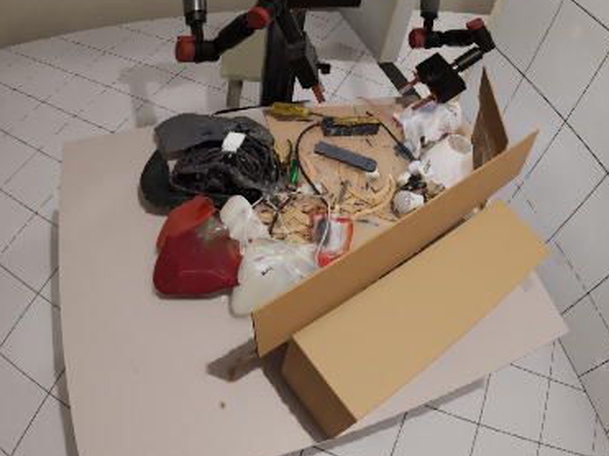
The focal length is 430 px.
Operator: Give the depth of the cardboard sheet at pixel <329, 176> relative to the camera. Measure in millimetres.
Robot: 1138 mm
Operator: Give the depth of the dark red plastic bag at pixel <194, 274> relative to the camera. Measure in millimetres.
Robot: 838 mm
Operator: Give the depth of the white plastic bag at pixel <296, 263> relative to the camera. Measure in millimetres.
Robot: 905 mm
Operator: Give the depth of the black plastic bag at pixel <187, 125> relative to the camera. Measure in millimetres.
Robot: 1121 mm
Operator: Give the depth of the cardboard carton at pixel <494, 248> relative to the camera. Measure in millimetres.
Robot: 800 mm
Operator: Give the depth of point <317, 64> relative to the camera. Measure in millimetres.
Robot: 1056 mm
